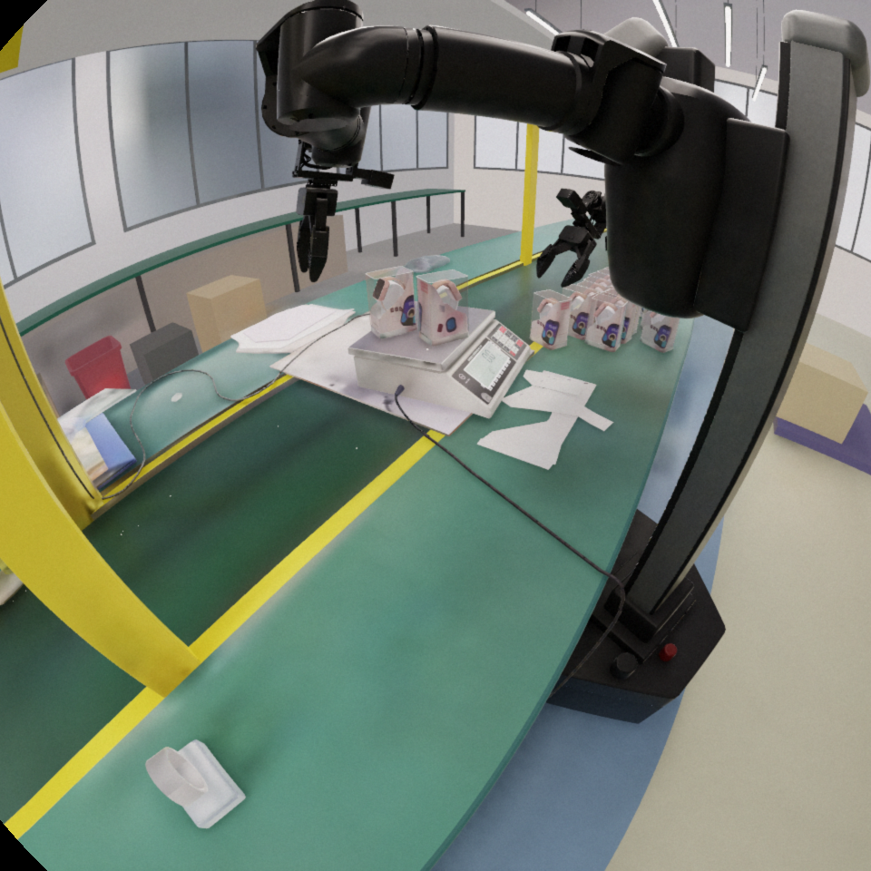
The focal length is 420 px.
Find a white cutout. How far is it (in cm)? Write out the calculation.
Pixel: (525, 397)
Edges: (512, 393), (605, 417)
Apparent span = √((605 - 512)² + (417 - 393)²) = 96 px
Real span ≈ 19.8 cm
Distance = focal length × real span / apparent span = 420 × 19.8 / 96 = 86.6 cm
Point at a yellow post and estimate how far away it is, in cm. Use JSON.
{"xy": [80, 599], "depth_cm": 23.9}
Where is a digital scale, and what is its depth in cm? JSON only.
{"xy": [498, 355], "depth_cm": 88.6}
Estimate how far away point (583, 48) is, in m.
0.265
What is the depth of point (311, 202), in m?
0.562
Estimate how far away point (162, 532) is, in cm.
56.3
